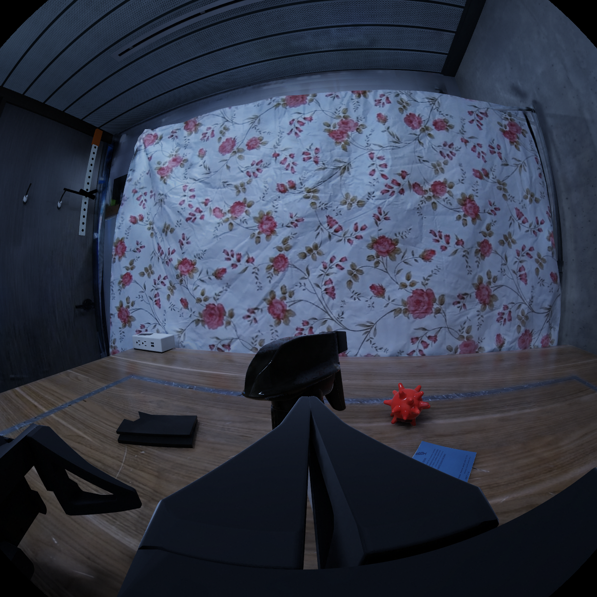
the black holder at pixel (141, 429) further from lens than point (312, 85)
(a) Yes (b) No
b
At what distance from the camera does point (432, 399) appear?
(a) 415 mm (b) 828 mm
a
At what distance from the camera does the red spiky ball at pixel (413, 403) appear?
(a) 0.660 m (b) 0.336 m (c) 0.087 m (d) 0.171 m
b
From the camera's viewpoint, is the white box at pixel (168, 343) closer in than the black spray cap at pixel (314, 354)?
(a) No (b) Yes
a
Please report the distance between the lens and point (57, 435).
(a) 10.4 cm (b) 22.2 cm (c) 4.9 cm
a
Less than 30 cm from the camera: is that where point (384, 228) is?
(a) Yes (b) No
b
